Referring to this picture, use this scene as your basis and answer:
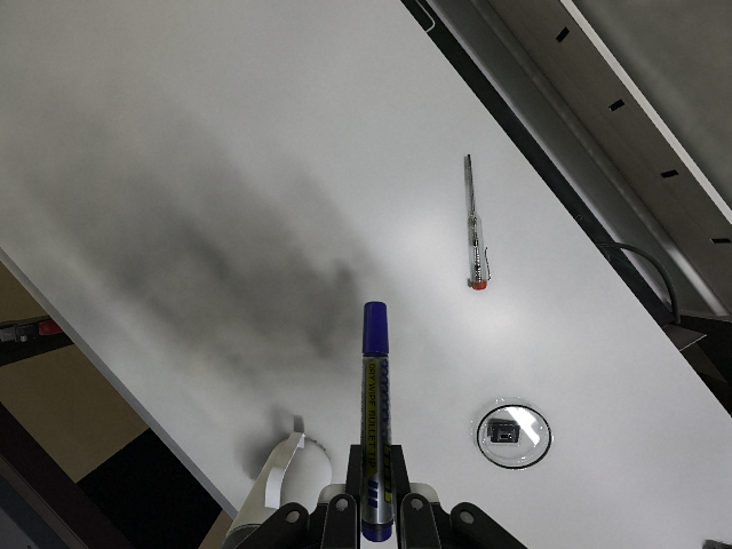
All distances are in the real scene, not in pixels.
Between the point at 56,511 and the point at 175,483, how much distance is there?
0.299 metres

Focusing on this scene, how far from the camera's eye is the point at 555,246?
9.36 inches

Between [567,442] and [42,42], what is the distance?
767 mm

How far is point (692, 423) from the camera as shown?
0.246m

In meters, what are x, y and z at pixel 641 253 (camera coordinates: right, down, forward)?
(0.351, -0.027, 0.287)

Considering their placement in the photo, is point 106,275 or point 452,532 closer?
point 452,532

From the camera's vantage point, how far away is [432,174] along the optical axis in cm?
24.0

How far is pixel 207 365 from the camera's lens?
0.960 ft

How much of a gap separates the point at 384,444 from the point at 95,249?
1.349 ft

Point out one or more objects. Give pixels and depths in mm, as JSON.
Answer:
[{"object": "marker pen", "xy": [380, 495], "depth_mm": 121}]

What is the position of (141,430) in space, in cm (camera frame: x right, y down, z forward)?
(-120.0, 83.4, 120.2)

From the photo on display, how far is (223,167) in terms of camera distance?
10.25 inches

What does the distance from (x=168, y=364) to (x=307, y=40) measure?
420mm

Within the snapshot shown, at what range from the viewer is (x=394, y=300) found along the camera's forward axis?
0.260 metres

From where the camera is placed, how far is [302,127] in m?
0.247

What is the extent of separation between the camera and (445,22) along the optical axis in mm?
342

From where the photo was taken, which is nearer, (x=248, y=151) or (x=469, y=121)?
(x=469, y=121)

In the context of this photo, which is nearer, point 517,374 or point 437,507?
point 437,507
